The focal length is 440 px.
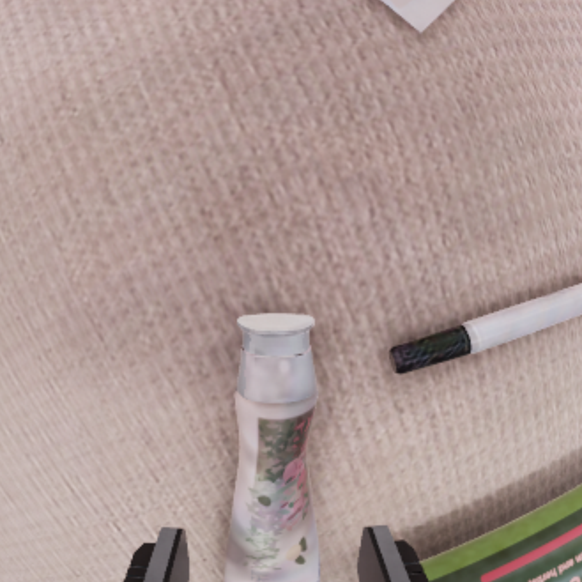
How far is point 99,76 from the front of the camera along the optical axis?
0.175 metres

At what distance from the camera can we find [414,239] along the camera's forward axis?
0.642 ft

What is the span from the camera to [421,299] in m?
0.200

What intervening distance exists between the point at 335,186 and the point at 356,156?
0.017 metres

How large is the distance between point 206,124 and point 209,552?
0.228 metres

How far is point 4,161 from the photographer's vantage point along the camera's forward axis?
0.581ft

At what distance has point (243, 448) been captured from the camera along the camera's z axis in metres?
0.171

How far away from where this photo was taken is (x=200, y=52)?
0.579 feet

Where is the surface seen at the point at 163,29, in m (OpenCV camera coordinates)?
(-0.056, -0.124, 0.173)

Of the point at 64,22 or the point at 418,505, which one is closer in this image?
the point at 64,22

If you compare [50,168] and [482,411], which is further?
[482,411]

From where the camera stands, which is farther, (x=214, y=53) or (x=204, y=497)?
(x=204, y=497)

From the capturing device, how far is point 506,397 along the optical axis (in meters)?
0.211

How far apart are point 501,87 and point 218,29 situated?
0.138 meters

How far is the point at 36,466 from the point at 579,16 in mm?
407

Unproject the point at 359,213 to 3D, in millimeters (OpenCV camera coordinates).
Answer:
(31, -35, 192)

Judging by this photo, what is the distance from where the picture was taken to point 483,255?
0.651ft
